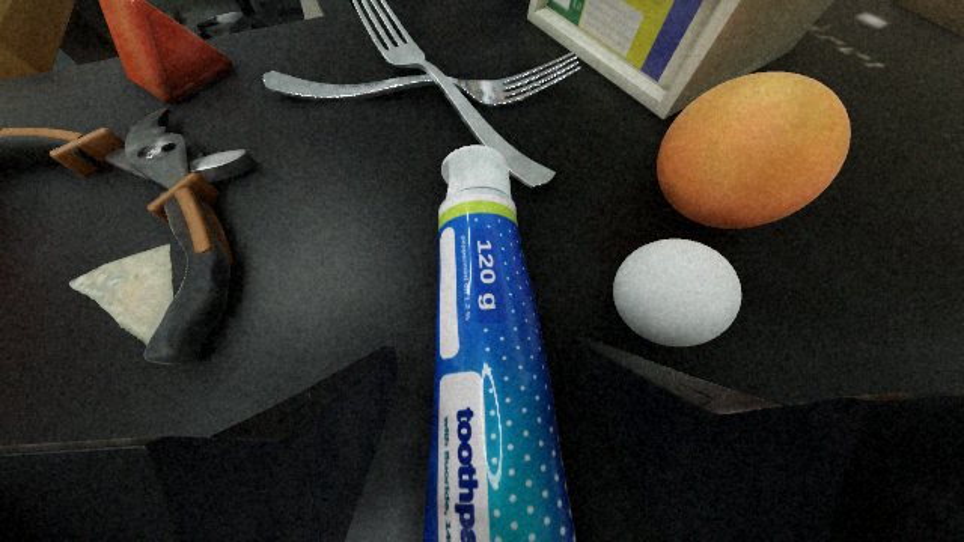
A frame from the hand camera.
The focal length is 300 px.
Question: Left or right of the gripper: the silver cutlery at (274, 80)?
Answer: left

Question: Of the fork at (398, 53) and the orange red wedge block at (175, 77), which do my fingertips lie closer to?
Answer: the fork

Question: Operator check: the orange ball at (746, 169) left or right of TCP?
Answer: right

